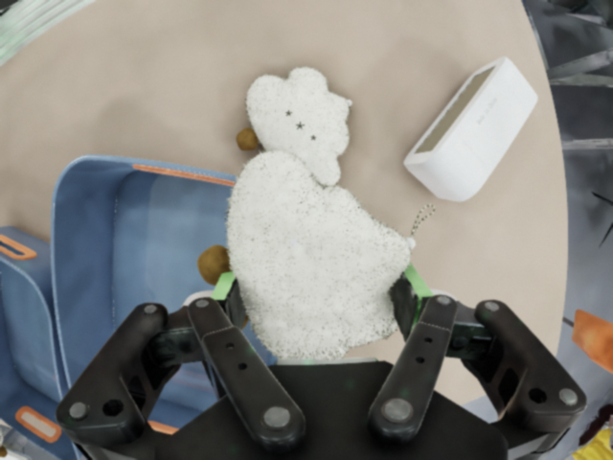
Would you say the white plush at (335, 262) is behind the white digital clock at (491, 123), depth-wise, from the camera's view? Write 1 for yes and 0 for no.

0

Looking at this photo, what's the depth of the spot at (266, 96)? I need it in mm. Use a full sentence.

Relative to the camera, the spot at (266, 96) sits at a depth of 220 millimetres.

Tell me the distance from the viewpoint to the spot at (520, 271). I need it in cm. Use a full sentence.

The estimated depth of the spot at (520, 271) from the camera is 29.6 centimetres.

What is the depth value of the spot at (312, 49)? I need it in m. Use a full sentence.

The spot at (312, 49) has a depth from the camera of 0.250 metres.

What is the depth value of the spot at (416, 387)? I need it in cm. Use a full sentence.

The camera sees the spot at (416, 387) at a depth of 6.1 centimetres.

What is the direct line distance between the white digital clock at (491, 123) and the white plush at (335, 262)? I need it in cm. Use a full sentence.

Going straight from the white digital clock at (491, 123) to the white plush at (335, 262) covers 18.4 centimetres.

